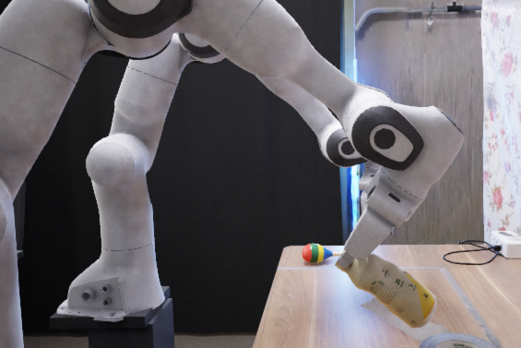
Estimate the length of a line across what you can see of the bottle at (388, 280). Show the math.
Actual size ≈ 6.6 cm
Edge pixels: (376, 298), (399, 267)
Size in pixels = √((399 - 376)² + (298 - 267)²) = 39 px
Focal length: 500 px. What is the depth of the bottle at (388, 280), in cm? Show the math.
Distance = focal length · actual size / size in pixels = 500 · 6.6 / 39 = 84.6 cm
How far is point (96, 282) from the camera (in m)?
1.06
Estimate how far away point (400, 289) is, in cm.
81.2
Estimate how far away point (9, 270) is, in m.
0.59
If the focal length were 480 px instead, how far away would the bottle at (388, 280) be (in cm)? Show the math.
Distance = focal length · actual size / size in pixels = 480 · 6.6 / 39 = 81.2 cm
